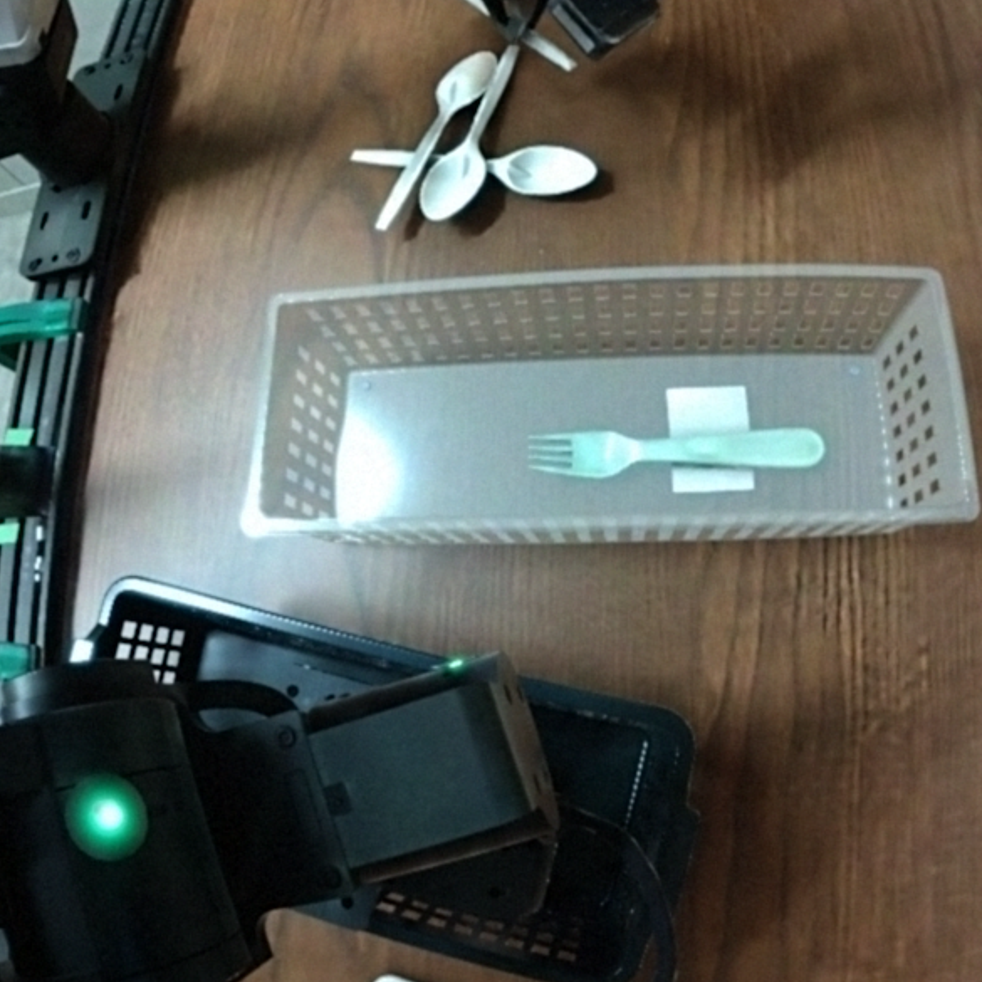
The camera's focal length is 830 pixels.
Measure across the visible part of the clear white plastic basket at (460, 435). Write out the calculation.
Physical size ≈ 13.3 cm
Opposite edges: (606, 268), (612, 542)
Size in the image = √((612 − 606)² + (542 − 268)²) = 274 px
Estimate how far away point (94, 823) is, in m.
0.151
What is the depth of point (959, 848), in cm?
36.3
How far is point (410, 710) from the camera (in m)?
0.201
